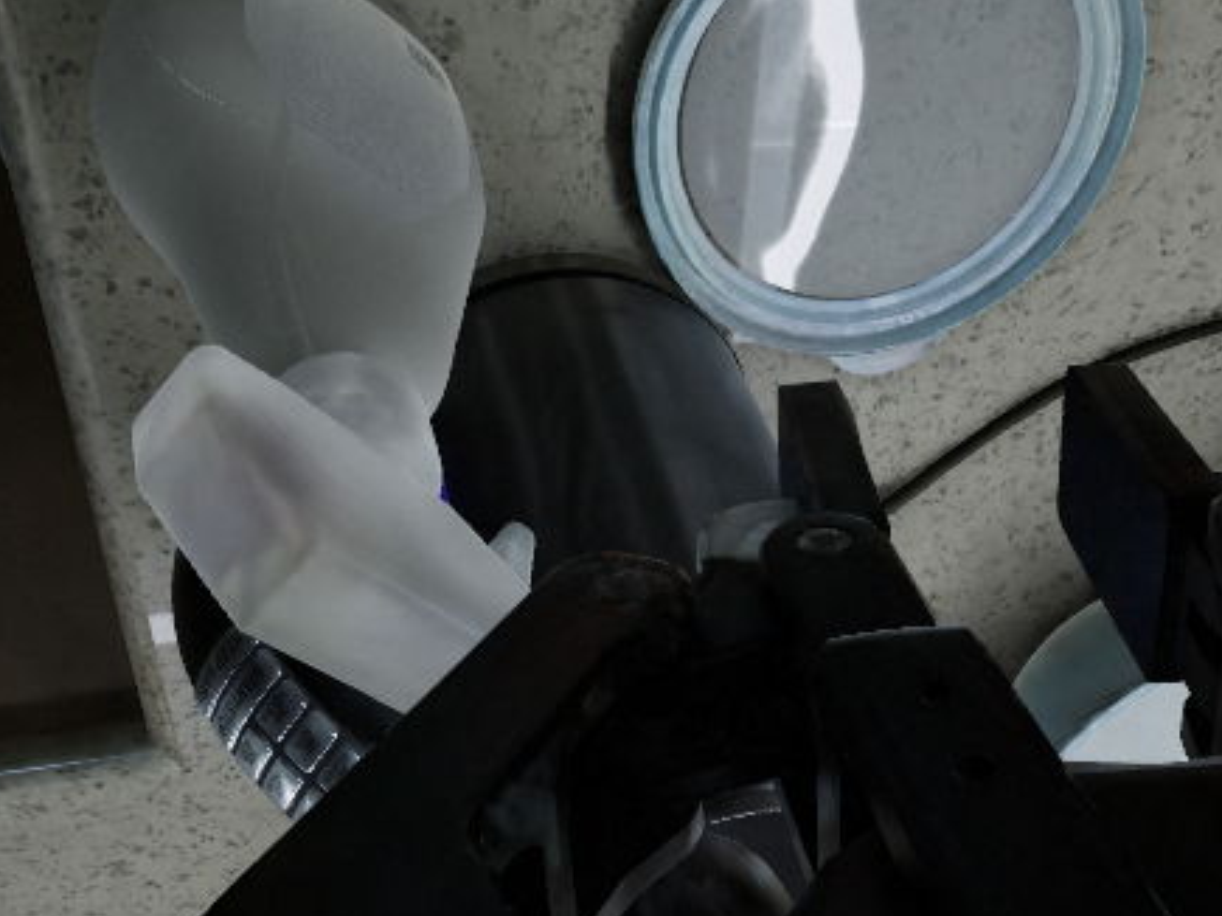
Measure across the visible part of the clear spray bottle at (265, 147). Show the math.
Physical size ≈ 9.7 cm
Edges: (90, 106), (485, 199)
Size in the image = √((485 − 90)² + (199 − 106)²) = 406 px
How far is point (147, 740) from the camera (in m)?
0.59
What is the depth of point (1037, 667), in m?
0.64
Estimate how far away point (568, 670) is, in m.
0.11
